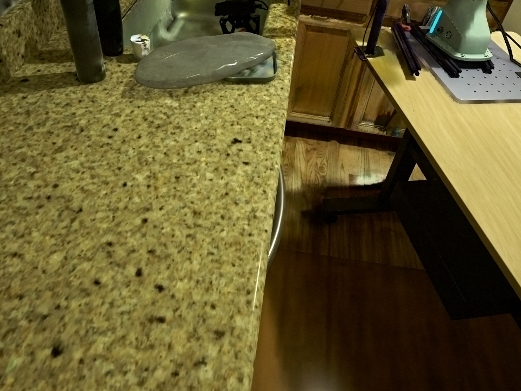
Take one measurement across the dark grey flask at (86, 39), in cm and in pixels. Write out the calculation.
True span ≈ 6.2 cm
Edges: (70, 43), (99, 36)
Span in pixels = sqrt((99 - 70)^2 + (43 - 36)^2) = 30 px
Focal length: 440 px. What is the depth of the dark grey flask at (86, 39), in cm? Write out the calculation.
Distance = focal length * true span / span in pixels = 440 * 6.2 / 30 = 90.9 cm
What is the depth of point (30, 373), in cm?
55.0
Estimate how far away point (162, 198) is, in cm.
77.8
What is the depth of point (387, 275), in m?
1.835
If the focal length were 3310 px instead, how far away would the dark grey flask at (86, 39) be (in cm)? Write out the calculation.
Distance = focal length * true span / span in pixels = 3310 * 6.2 / 30 = 684.1 cm
